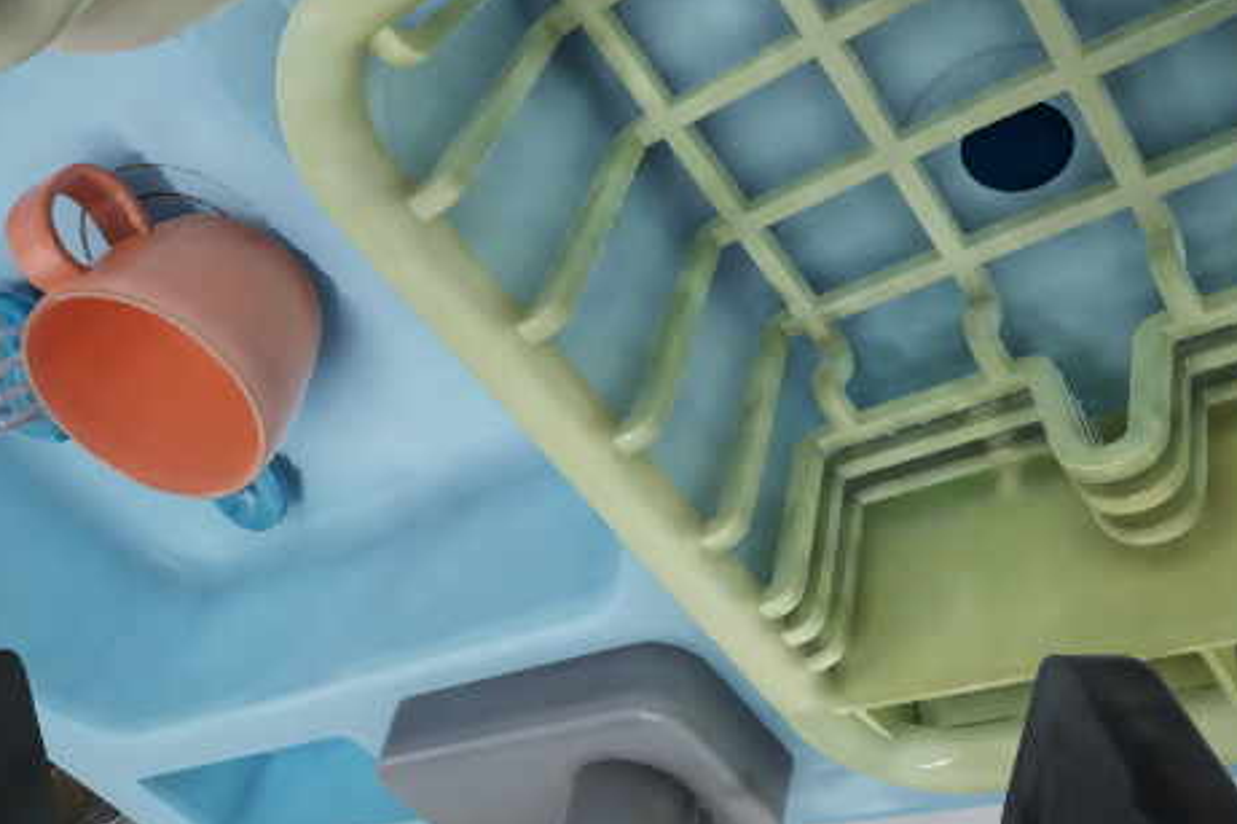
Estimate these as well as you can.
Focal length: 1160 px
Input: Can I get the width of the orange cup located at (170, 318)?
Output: approximately 56 mm
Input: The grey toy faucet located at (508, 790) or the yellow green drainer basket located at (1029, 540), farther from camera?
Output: the grey toy faucet
